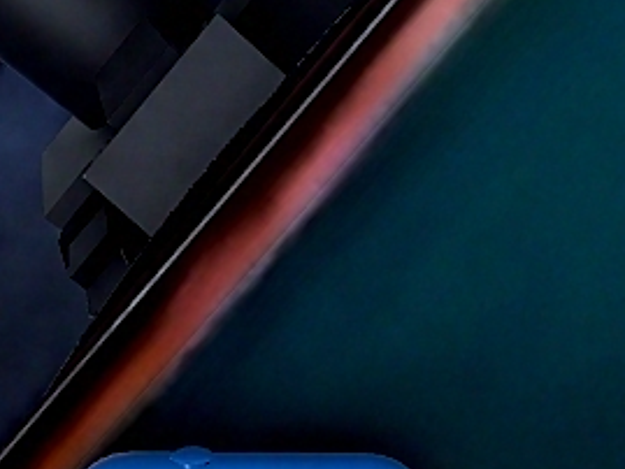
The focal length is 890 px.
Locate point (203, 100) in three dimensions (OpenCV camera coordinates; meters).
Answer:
(-0.022, -0.026, 0.177)

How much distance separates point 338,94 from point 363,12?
0.111 feet

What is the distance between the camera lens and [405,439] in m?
0.11

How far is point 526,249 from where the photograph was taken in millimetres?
112

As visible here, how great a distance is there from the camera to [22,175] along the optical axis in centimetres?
84.0

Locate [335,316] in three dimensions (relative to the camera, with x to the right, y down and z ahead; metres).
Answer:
(0.003, 0.011, 0.112)

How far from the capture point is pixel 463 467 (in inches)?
4.53

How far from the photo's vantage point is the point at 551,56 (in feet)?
0.36

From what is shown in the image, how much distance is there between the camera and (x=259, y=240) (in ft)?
0.37

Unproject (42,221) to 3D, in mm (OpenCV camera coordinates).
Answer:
(-259, -12, 847)

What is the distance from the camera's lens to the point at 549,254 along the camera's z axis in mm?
112

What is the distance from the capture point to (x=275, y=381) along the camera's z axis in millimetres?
113

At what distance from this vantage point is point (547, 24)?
0.356ft
